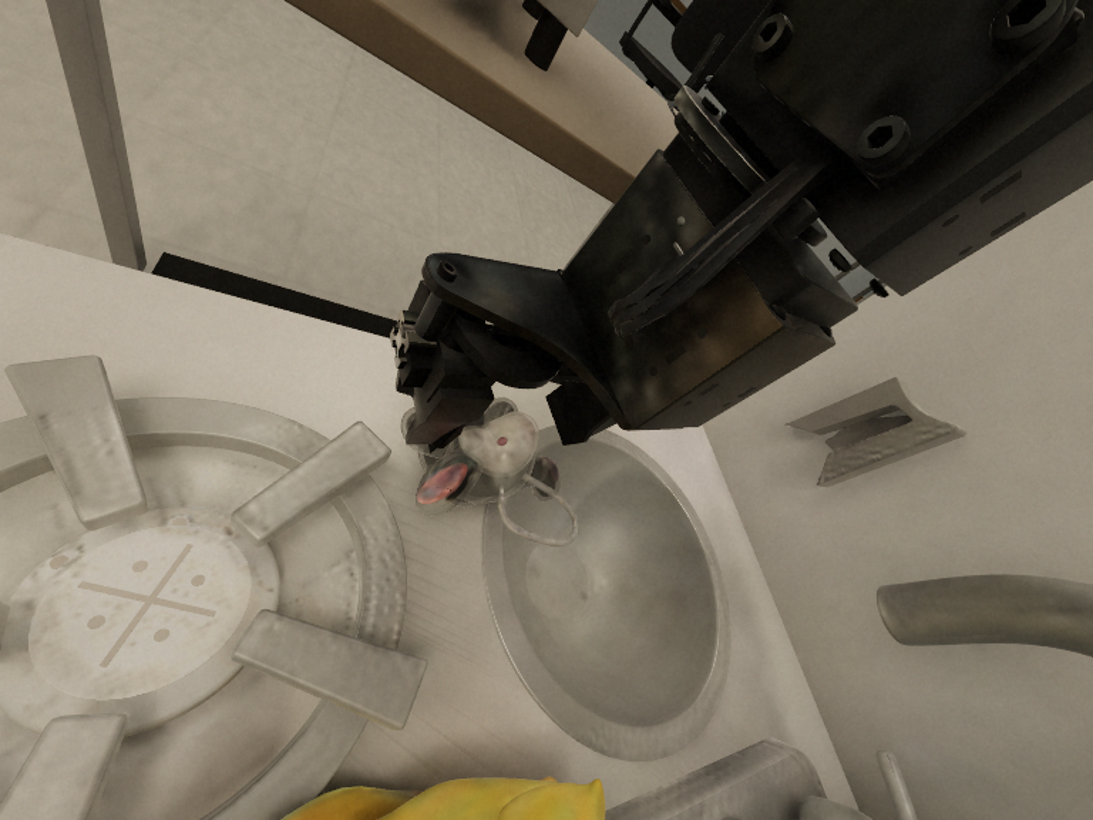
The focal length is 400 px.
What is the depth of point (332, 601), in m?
0.132
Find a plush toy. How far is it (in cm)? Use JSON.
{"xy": [477, 456], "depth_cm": 13.7}
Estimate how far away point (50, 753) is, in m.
0.076
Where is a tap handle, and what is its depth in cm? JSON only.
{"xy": [904, 799], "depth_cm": 14.8}
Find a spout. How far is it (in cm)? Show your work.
Pixel: (1021, 607)
Endpoints: (983, 643), (987, 575)
Apparent size = sqrt((987 - 983)**2 + (643 - 575)**2) = 68 px
Physical size ~ 2.1 cm
Depth = focal length * physical size / apparent size = 400 * 2.1 / 68 = 12.4 cm
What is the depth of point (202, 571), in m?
0.109
